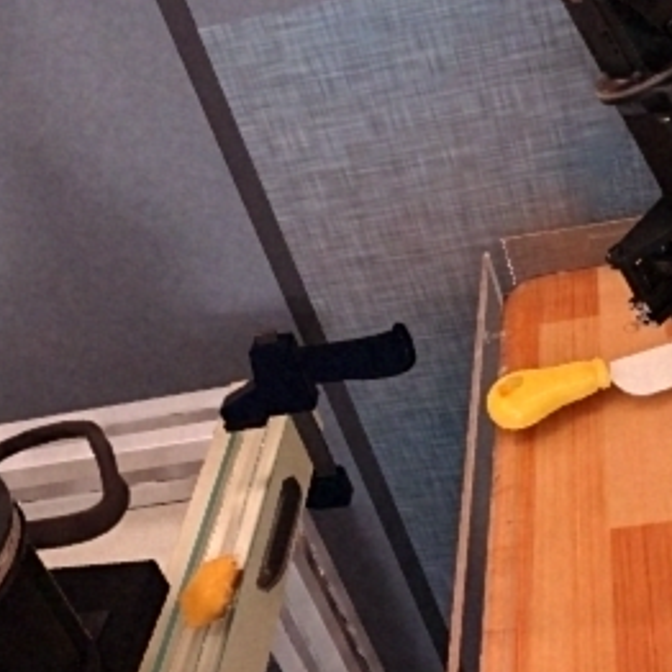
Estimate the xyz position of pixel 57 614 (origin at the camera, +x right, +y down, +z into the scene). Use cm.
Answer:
(-9.9, 9.8, 44.2)

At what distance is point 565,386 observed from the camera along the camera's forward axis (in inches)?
19.15

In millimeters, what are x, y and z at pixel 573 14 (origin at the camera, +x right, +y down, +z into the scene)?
(78, -106, 349)

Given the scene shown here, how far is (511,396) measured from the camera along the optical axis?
0.49 m

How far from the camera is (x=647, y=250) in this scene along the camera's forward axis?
13.67 inches

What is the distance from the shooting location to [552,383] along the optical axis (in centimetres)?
48.8

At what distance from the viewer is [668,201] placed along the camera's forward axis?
14.33 inches

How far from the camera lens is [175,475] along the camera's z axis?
61.1 cm

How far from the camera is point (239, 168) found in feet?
2.03

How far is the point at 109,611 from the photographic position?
0.48 metres

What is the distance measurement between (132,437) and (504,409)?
210mm

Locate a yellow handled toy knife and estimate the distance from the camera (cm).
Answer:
(545, 396), 48.5 cm
